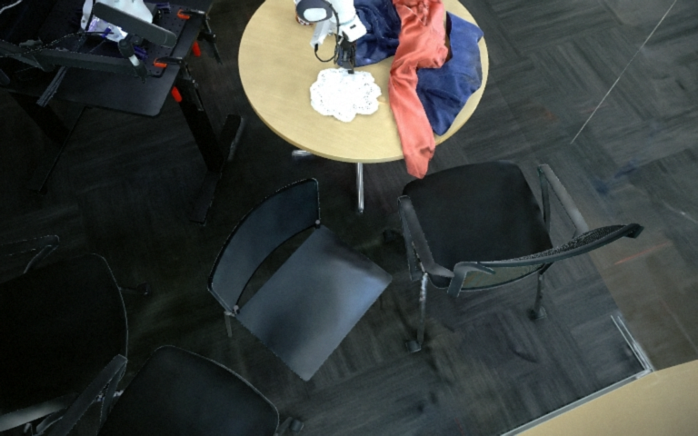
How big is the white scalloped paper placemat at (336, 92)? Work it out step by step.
True size ~ 23.8 cm
Opposite edges: (309, 88), (377, 100)
Apparent size = sqrt((377 - 309)**2 + (100 - 88)**2) = 69 px
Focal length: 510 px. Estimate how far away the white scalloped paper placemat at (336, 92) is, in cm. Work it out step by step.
Depth = focal length * true size / apparent size = 510 * 23.8 / 69 = 175.9 cm
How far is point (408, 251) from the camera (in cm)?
180.7
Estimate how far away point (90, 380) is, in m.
1.561
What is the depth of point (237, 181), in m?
2.437
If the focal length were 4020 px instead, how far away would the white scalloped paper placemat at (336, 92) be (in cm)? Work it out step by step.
Depth = focal length * true size / apparent size = 4020 * 23.8 / 69 = 1386.6 cm
